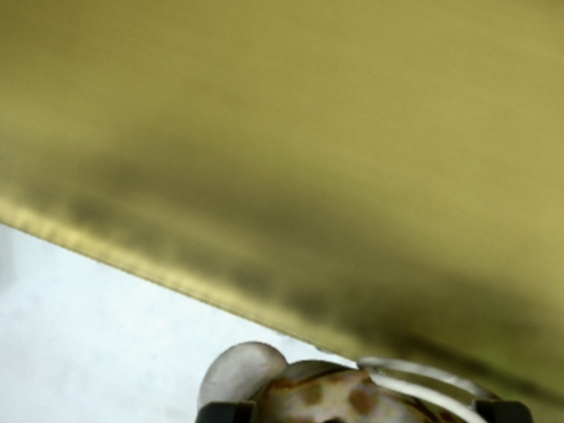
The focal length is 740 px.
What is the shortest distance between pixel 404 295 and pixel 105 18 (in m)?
0.090

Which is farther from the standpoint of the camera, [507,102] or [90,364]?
[90,364]

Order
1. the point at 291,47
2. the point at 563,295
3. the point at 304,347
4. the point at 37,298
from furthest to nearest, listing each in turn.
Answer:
the point at 37,298
the point at 304,347
the point at 291,47
the point at 563,295

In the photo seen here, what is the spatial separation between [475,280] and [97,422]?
33.60 inches

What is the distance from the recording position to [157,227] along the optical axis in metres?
0.158

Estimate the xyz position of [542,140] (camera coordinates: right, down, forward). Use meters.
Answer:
(0.053, -0.015, 0.147)

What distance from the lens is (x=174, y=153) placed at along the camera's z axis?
16.1 centimetres

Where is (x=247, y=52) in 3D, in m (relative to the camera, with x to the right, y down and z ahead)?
(-0.007, -0.034, 0.162)

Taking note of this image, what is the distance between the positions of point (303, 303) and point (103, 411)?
833 mm

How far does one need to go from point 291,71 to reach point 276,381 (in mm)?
83

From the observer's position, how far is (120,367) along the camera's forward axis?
93.0 cm

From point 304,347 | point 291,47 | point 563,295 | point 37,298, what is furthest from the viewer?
point 37,298

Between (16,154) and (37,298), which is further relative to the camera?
(37,298)

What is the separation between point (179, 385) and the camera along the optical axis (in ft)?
2.995

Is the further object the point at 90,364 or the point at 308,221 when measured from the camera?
the point at 90,364

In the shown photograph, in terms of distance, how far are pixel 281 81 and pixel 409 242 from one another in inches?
1.74

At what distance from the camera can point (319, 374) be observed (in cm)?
9.3

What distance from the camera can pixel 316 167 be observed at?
0.508 ft

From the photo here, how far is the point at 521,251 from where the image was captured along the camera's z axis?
14.4cm

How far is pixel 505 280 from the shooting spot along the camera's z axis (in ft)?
0.470

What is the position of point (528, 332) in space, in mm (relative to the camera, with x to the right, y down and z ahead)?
(48, 24, 141)

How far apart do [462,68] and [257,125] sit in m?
0.045

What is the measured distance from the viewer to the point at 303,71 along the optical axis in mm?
159
